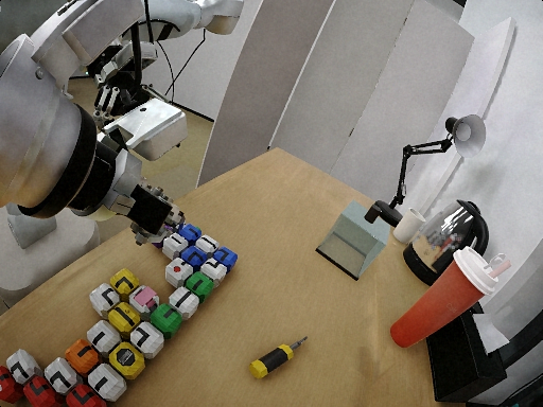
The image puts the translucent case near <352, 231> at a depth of 39.7 centimeters.
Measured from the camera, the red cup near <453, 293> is 23.6 centimeters away.
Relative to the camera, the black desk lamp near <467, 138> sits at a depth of 48.8 centimeters.
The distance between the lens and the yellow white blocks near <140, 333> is 17.4 centimeters.
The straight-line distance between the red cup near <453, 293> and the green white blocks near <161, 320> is 36.3 centimeters.
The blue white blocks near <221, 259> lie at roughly 30.4 centimeters from the camera.
